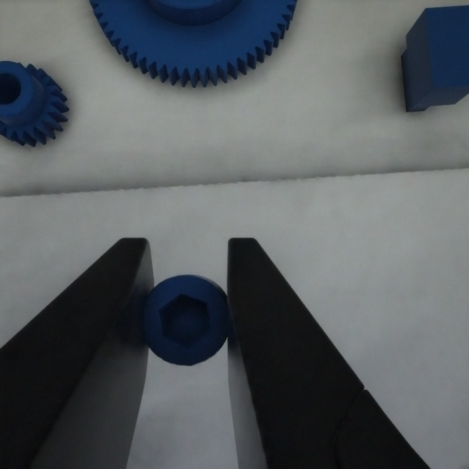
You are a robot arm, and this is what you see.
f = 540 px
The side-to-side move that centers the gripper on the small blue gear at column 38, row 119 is 48 millimetres left.
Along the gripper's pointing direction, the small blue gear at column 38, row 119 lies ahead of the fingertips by 77 millimetres.
